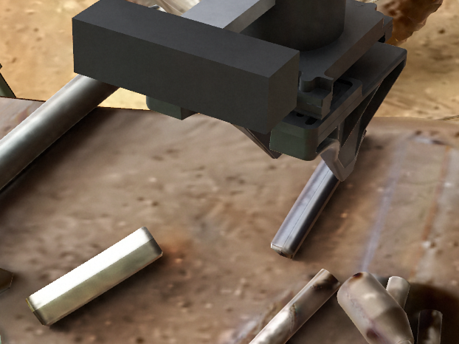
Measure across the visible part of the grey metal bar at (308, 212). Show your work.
Real size: about 1.5 cm
Endpoints: (294, 203), (317, 217)
Apparent size = sqrt((317 - 294)^2 + (217 - 203)^2) = 27 px
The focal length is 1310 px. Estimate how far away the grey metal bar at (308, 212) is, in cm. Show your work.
Distance from the camera = focal length * real size / apparent size = 1310 * 1.5 / 27 = 72.8 cm
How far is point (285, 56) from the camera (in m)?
0.50
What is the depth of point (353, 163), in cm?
66.8
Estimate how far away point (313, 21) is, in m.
0.56
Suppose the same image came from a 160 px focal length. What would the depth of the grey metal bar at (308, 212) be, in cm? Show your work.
Distance from the camera = focal length * real size / apparent size = 160 * 1.5 / 27 = 8.9 cm
